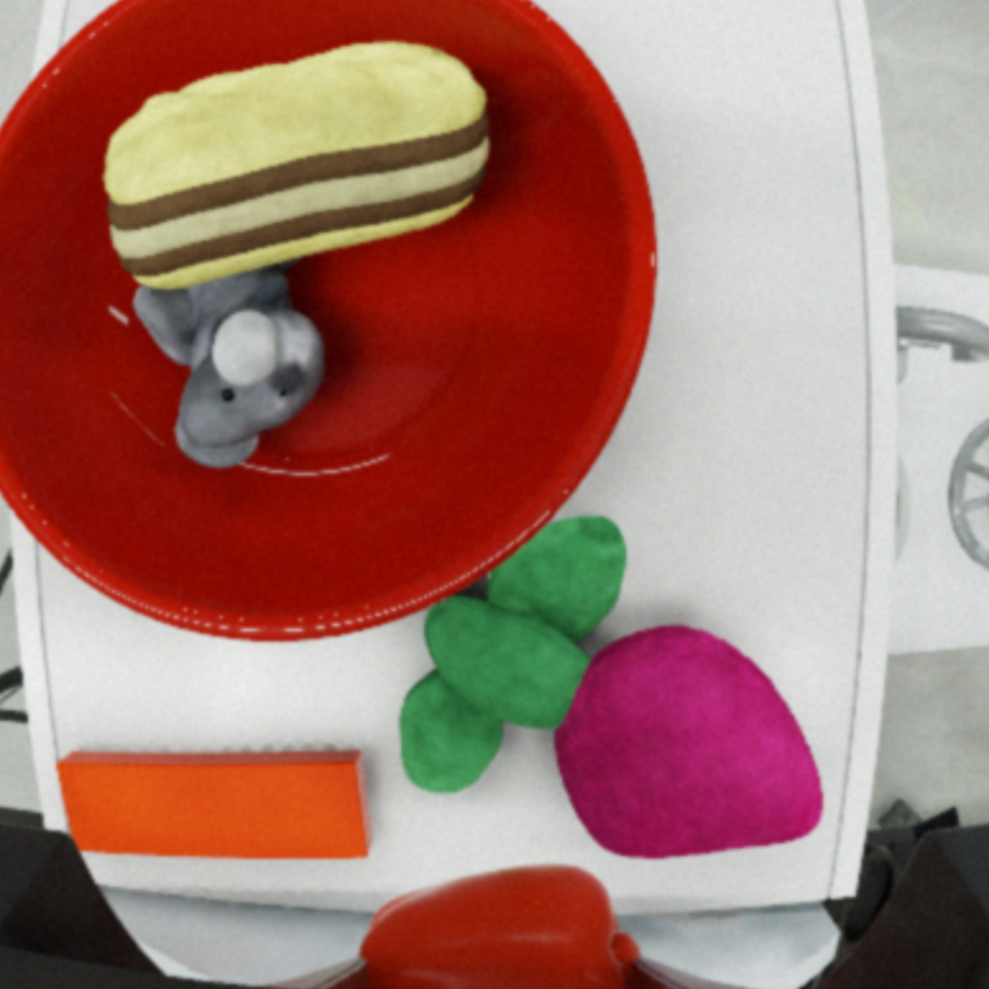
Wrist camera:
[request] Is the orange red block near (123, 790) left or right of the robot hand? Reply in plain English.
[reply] From the hand's current position, the orange red block near (123, 790) is to the left.
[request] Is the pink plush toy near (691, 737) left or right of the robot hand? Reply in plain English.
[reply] From the hand's current position, the pink plush toy near (691, 737) is to the right.
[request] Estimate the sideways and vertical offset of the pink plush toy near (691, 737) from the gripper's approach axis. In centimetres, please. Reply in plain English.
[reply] To line the gripper up with the pink plush toy near (691, 737) in its own frame, it should move 4.5 centimetres to the right and 1.9 centimetres up.
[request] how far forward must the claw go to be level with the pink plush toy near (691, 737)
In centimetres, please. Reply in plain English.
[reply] The gripper's remaining advance to be level with the pink plush toy near (691, 737) is 5.4 centimetres.
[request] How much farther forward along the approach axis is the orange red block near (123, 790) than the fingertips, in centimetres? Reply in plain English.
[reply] Depth-wise, along the approach, the orange red block near (123, 790) lies in front of the fingers by 7.0 centimetres.
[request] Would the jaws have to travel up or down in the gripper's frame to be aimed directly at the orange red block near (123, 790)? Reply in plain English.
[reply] In the tool frame, pointing straight at the orange red block near (123, 790) requires the gripper to move down.
